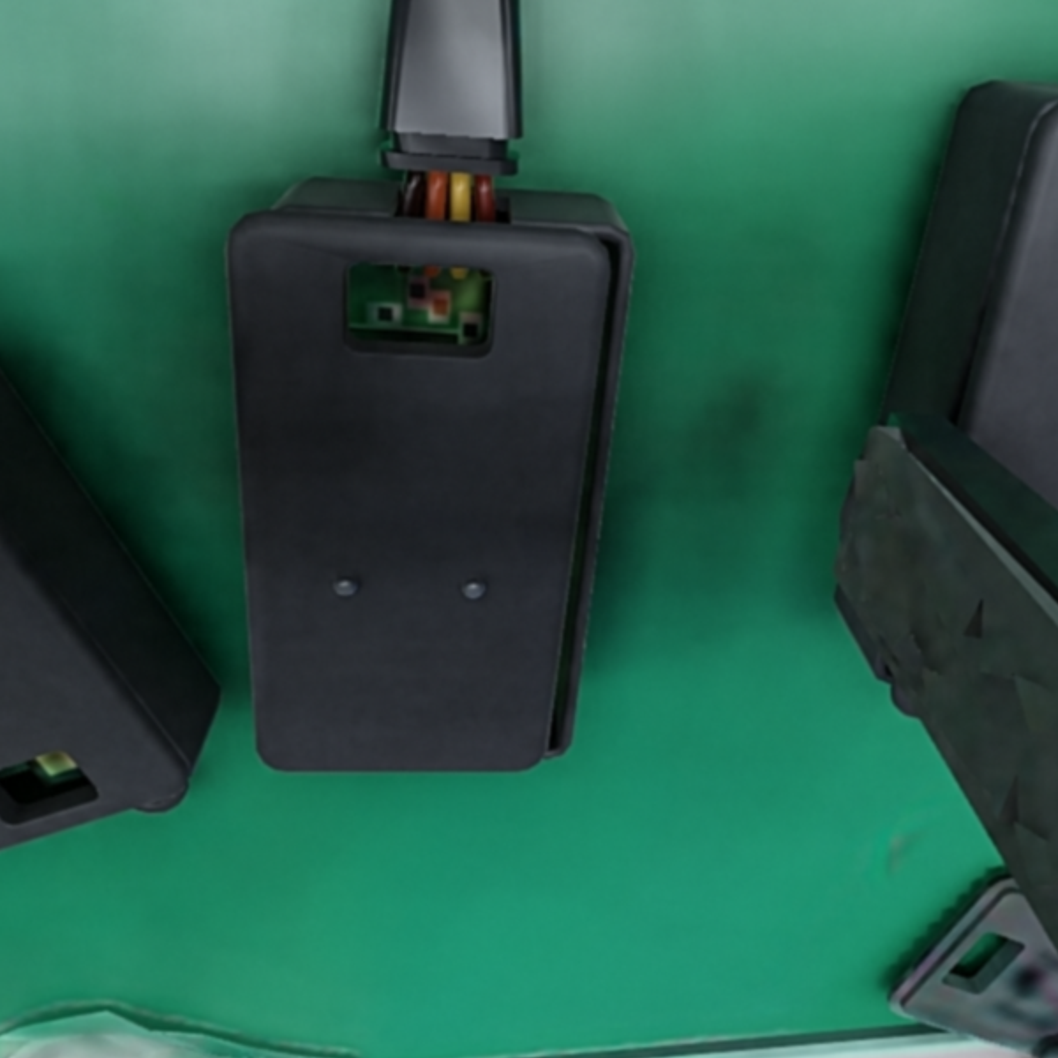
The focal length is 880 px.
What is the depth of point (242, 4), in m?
0.086
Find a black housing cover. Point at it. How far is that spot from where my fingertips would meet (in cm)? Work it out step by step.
Where the fingertips would meet: at (406, 476), depth ≈ 7.4 cm
Black housing cover: at (480, 448), depth ≈ 8.8 cm
Ahead = object depth − fingertip depth = 8.8 − 7.4 = 1.4 cm
Right of the fingertips ≈ 0.6 cm
Down from the fingertips ≈ -0.2 cm
Total distance = √(ahead² + right² + down²) = √(1.4² + 0.6² + (-0.2)²) = 1.5 cm
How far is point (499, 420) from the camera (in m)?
0.087
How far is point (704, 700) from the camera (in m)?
0.127
